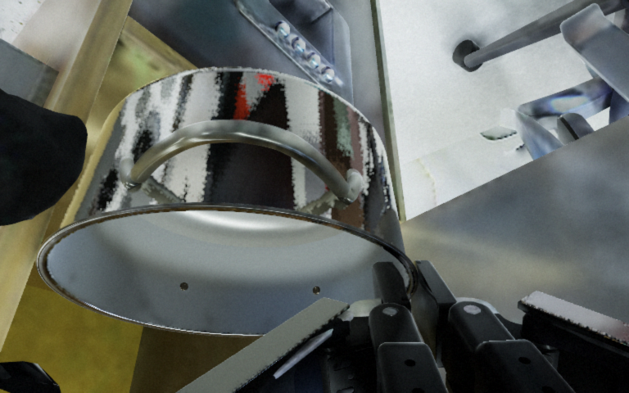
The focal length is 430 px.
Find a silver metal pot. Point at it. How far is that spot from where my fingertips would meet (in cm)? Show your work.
Where the fingertips would meet: at (402, 283), depth ≈ 16.8 cm
Silver metal pot: at (287, 192), depth ≈ 11.3 cm
Ahead = object depth - fingertip depth = 11.3 - 16.8 = -5.5 cm
Right of the fingertips ≈ -4.1 cm
Down from the fingertips ≈ -3.5 cm
Straight-line distance = √(ahead² + right² + down²) = √((-5.5)² + (-4.1)² + (-3.5)²) = 7.7 cm
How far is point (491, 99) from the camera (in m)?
1.268
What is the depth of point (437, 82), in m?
1.213
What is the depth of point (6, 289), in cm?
12.6
